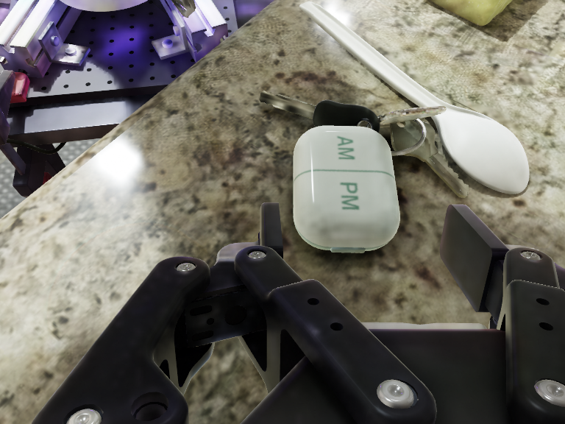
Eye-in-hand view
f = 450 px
wrist cam up-down from the gripper axis to the small white plastic pill box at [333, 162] (inches; positive means up): +0.6
TCP to the white spoon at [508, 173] along tool axis (inches): 1.6
closer to gripper tips (the keys, the spot at [407, 12]): keys
